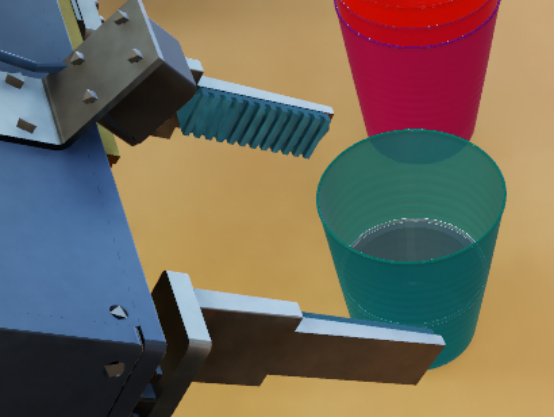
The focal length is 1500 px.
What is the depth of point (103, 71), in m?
0.38
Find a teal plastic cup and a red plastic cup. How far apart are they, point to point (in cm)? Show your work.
Teal plastic cup: at (435, 194), depth: about 63.6 cm
Red plastic cup: at (380, 33), depth: about 65.1 cm
Gap in the image plane: about 7.4 cm
Depth gap = 65.1 - 63.6 = 1.5 cm
Total distance = sqrt(gap in the image plane^2 + depth gap^2) = sqrt(7.4^2 + 1.5^2) = 7.6 cm
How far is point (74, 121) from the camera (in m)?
0.38
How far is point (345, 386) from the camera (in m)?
0.64
